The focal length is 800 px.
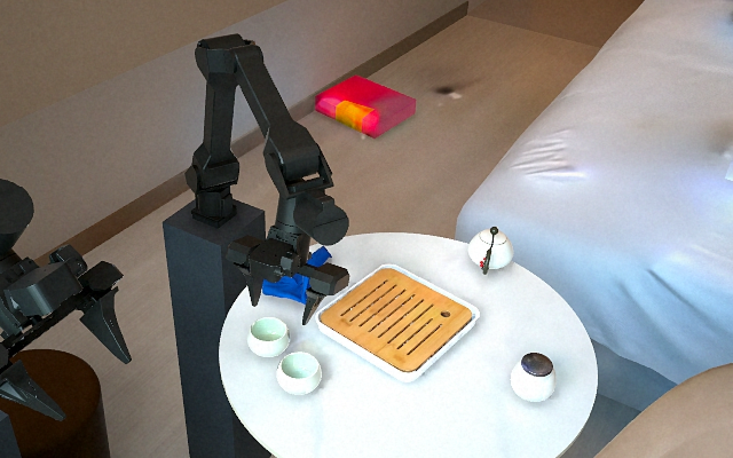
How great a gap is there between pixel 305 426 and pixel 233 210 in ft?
1.762

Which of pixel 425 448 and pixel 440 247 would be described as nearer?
pixel 425 448

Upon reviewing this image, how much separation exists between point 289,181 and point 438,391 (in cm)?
38.6

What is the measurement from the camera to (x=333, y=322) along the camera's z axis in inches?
50.81

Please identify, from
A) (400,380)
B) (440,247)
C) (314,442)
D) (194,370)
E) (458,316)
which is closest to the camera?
(314,442)

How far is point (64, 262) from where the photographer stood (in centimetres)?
76.0

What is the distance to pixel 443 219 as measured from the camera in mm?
2914

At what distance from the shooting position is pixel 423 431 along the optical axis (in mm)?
1147

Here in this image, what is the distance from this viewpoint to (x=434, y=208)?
9.732 ft

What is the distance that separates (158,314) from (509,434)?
1518mm

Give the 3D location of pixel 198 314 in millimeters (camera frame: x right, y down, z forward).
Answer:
(-339, 173, 1625)

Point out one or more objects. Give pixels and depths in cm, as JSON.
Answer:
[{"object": "white tea canister", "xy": [522, 387], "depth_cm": 118.3}, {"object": "white teapot", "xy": [489, 258], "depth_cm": 140.7}, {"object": "white rectangular tray", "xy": [330, 333], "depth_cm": 128.3}, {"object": "tea cup", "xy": [261, 341], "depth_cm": 122.2}]

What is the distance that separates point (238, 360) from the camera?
1.244m

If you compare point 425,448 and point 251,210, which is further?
point 251,210

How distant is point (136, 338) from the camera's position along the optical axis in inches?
91.81

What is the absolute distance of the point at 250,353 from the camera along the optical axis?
4.125 ft

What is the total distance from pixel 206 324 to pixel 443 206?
1511 mm

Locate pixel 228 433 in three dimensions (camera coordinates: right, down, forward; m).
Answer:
(-0.308, 0.456, 1.792)
